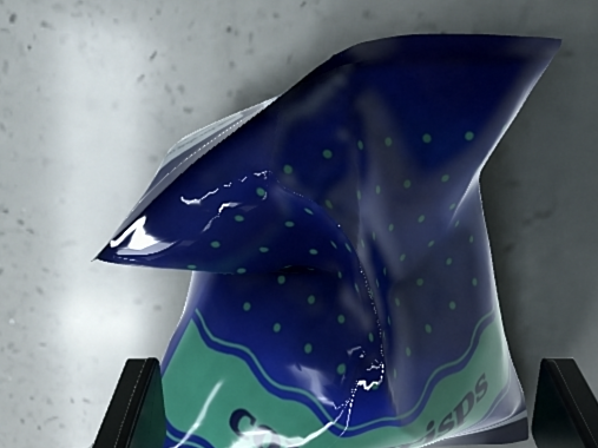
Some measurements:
The blue chip bag at column 343, row 206: more than 3.3 inches from the lens or not?
Answer: Yes.
How far is the surface at column 224, row 107 away from the blue chip bag at column 343, row 206? Tell me briefly.
Answer: Close to 3.1 inches.
Is the distance from the camera to the surface at column 30, row 201 smaller than the distance from the camera to the surface at column 441, row 386?
Answer: No.
Please tell me the depth of the surface at column 107, row 17 as seen from the camera. Tell me briefly.
Answer: 9.1 inches, roughly.
How far away does the surface at column 516, row 64 sit from the point where this was shot? Tell me briefly.
Answer: Estimated at 7.3 inches.
Please report the distance between the lens and the surface at column 120, row 139. Tell me briefly.
Answer: Estimated at 9.4 inches.
From the camera's point of view, is the surface at column 224, row 107 or the surface at column 422, row 109 farther away? Tell me briefly.
Answer: The surface at column 224, row 107 is the more distant one.
